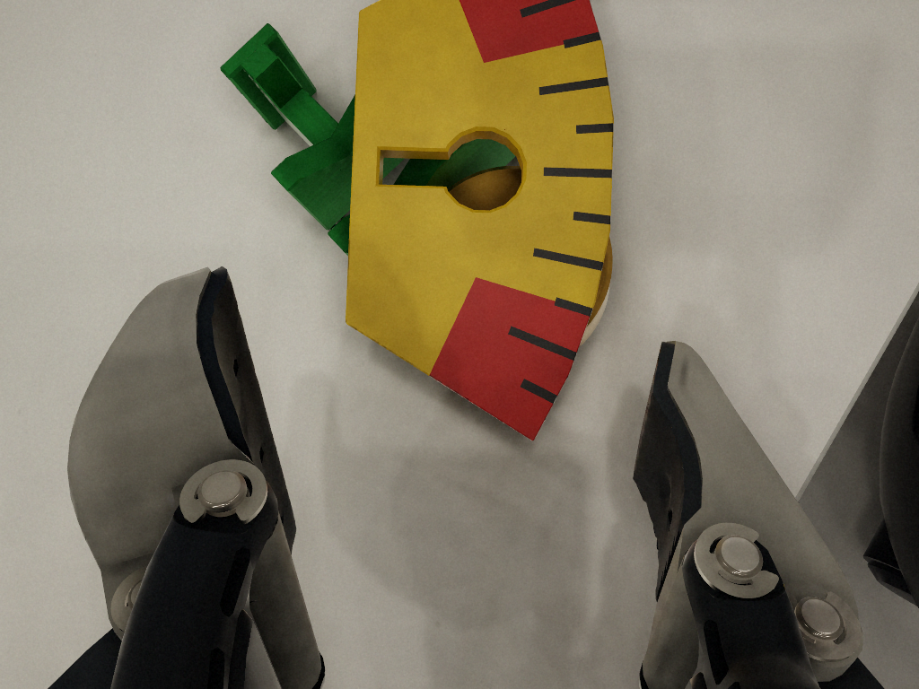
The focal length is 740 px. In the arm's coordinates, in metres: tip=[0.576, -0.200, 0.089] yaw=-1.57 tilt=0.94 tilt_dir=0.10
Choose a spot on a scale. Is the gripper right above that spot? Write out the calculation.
Scale: at (502, 82)
Where the gripper would land: (479, 349)
Error right in the picture ≈ 0.003 m
Error up in the picture ≈ 0.049 m
Picture right, in the arm's axes = (cos(yaw), sin(yaw)) = (cos(-1.57), sin(-1.57)) = (0.001, -1.000)
Picture up, in the arm's axes = (-sin(yaw), cos(yaw)) = (1.000, 0.001)
Move = error right · picture right + error up · picture up = 0.003 · (0.001, -1.000) + 0.049 · (1.000, 0.001) = (0.049, -0.003) m
New position = tip + move = (0.576, -0.200) + (0.049, -0.003) = (0.625, -0.203) m
Distance to move = √(0.049² + (-0.003)²) = 0.049 m
Lined up (within 0.02 m)? 0.049 ≥ 0.02, so no
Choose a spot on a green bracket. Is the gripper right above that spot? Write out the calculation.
Green bracket: at (270, 55)
Where the gripper would land: (479, 349)
Error right in the picture ≈ -0.045 m
Error up in the picture ≈ 0.061 m
Picture right, in the arm's axes = (cos(yaw), sin(yaw)) = (cos(-1.57), sin(-1.57)) = (0.001, -1.000)
Picture up, in the arm's axes = (-sin(yaw), cos(yaw)) = (1.000, 0.001)
Move = error right · picture right + error up · picture up = -0.045 · (0.001, -1.000) + 0.061 · (1.000, 0.001) = (0.061, 0.045) m
New position = tip + move = (0.576, -0.200) + (0.061, 0.045) = (0.637, -0.155) m
Distance to move = √(0.061² + 0.045²) = 0.076 m
Lined up (within 0.02 m)? 0.076 ≥ 0.02, so no
